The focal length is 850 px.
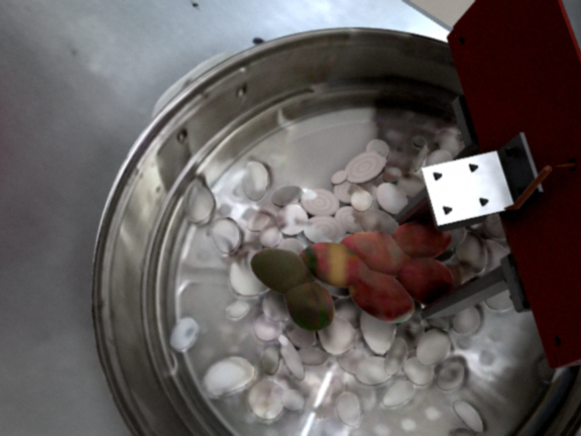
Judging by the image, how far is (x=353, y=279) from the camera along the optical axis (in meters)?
0.47

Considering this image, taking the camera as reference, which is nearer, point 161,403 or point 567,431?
point 567,431

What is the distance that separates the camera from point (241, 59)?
496mm

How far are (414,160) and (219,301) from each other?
0.15 meters

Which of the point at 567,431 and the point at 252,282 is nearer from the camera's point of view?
the point at 567,431

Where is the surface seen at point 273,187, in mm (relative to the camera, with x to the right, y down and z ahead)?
(-10, -19, 533)

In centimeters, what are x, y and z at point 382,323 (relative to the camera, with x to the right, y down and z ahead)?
(5.3, 6.0, 48.6)

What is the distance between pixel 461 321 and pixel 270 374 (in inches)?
4.49

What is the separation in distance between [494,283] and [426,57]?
15.3 centimetres

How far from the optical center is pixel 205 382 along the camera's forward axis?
0.50 m

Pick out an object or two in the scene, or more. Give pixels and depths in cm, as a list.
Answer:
- shallot slice (226,383): 49.7 cm

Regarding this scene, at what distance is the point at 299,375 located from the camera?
490mm

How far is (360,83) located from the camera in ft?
1.73

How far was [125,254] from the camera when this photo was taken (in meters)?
0.49

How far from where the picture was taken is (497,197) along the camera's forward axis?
364mm

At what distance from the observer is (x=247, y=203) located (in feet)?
1.75

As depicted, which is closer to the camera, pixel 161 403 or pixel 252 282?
pixel 161 403

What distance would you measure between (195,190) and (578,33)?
27.0 cm
